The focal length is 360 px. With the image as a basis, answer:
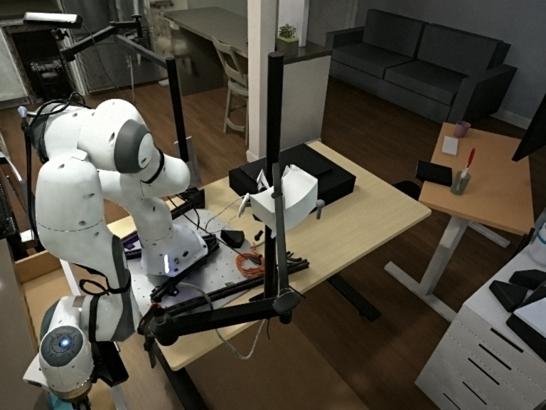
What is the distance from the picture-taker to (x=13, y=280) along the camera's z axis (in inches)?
41.26

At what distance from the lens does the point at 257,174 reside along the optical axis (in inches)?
59.89

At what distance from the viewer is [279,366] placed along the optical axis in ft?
5.923

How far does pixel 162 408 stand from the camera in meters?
1.637

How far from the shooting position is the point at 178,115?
1314 millimetres

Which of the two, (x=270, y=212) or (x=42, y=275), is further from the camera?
(x=42, y=275)

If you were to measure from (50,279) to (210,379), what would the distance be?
0.899m

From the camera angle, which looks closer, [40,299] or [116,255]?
[116,255]

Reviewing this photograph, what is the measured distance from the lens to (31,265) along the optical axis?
123.6 centimetres

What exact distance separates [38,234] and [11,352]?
43.8 cm

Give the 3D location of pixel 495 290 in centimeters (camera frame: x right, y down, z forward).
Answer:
(84.9, 32.6, 135.2)

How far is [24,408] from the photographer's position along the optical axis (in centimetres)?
78.6

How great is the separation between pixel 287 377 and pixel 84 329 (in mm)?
1279

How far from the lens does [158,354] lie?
1.744m

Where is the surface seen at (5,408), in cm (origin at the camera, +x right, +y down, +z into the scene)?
(-59.0, 44.9, 78.3)

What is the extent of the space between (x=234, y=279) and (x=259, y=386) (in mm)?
817

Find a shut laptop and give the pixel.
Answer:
[444,174]

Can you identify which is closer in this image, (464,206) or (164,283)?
(164,283)
